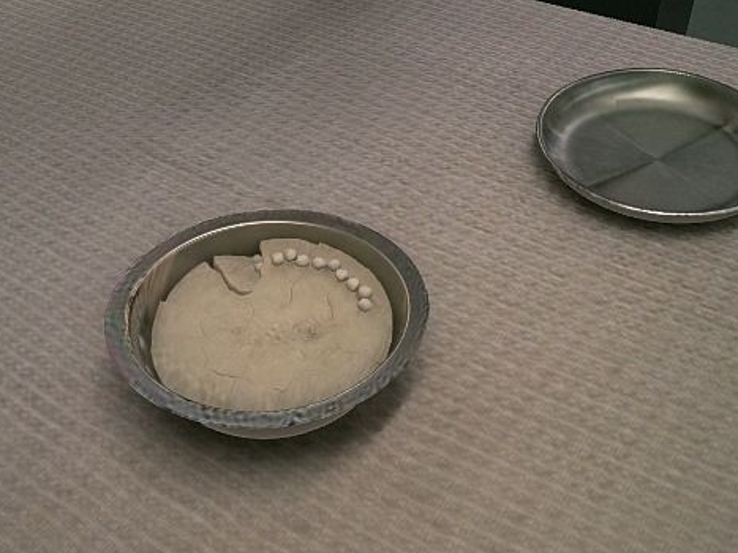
**The silver bowl at [229, 231] is how far from the camera?**
0.436 meters

**the camera and the silver plate at [593, 124] less than 0.83 meters apart? Write 1 for yes and 0 for no.**
1

**Point [576, 477] is it farther from camera than point [214, 264]? Write 1 for yes and 0 for no.**
0

**Is the distance from the camera to point [689, 185] greater than the distance to point [394, 356]? Write 1 for yes and 0 for no.**
1

**Range to point [443, 471]?**
0.378 meters

